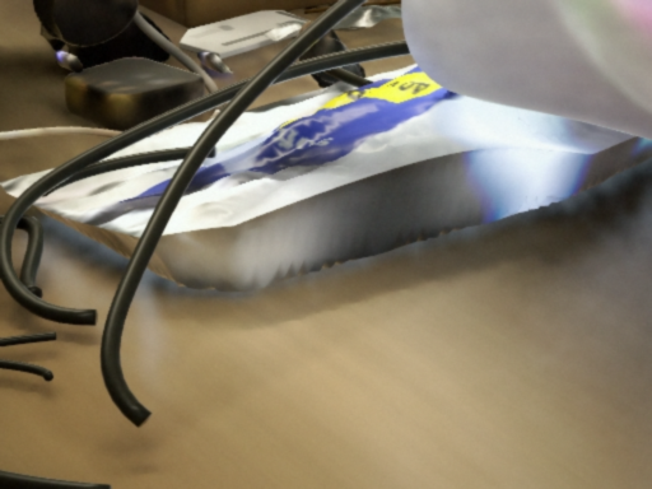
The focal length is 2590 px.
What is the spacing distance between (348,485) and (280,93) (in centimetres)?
45.0

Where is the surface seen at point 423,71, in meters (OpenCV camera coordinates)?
(0.038, -0.068, 1.019)

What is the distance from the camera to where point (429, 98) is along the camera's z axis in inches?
40.21

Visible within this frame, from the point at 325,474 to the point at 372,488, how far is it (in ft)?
0.06

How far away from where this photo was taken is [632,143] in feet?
3.51

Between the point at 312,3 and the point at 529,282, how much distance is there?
1.458ft

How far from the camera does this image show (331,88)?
1.12 metres

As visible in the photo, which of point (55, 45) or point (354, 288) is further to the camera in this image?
point (55, 45)

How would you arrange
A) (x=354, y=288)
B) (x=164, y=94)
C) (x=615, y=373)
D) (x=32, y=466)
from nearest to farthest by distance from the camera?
(x=32, y=466) → (x=615, y=373) → (x=354, y=288) → (x=164, y=94)

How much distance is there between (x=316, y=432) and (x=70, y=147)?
0.35 metres

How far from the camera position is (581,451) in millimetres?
816

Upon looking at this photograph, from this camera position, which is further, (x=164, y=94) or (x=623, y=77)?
(x=164, y=94)

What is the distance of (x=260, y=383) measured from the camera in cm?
88.0

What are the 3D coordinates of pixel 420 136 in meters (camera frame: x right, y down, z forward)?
(0.037, -0.042, 1.004)

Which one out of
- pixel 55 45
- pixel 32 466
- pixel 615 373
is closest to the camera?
pixel 32 466

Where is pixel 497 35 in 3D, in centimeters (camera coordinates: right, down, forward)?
(6.3, -7.7, 95.0)

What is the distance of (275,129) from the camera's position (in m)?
1.06

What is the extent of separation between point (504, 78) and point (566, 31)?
0.07 metres

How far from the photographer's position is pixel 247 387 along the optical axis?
878 mm

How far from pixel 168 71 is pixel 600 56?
1.155ft

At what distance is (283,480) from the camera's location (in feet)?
2.64

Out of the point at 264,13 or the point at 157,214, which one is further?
the point at 264,13

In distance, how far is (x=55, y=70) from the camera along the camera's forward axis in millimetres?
1279
